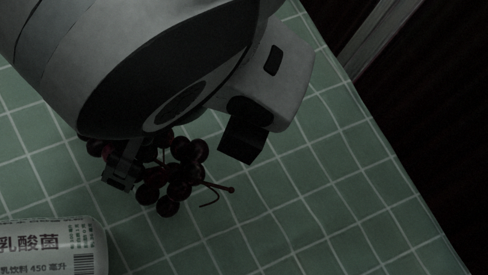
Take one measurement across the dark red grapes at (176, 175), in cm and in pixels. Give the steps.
Real size ≈ 7.1 cm
Endpoints: (136, 200), (207, 157)
Size in pixels = √((207 − 136)² + (200 − 157)²) = 83 px
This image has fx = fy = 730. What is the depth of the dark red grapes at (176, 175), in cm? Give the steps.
Distance = focal length × real size / size in pixels = 730 × 7.1 / 83 = 62.4 cm
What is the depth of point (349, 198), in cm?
74.4
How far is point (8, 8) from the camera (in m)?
0.334
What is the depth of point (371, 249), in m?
0.727
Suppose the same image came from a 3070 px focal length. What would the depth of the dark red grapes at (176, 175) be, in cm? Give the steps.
Distance = focal length × real size / size in pixels = 3070 × 7.1 / 83 = 262.6 cm
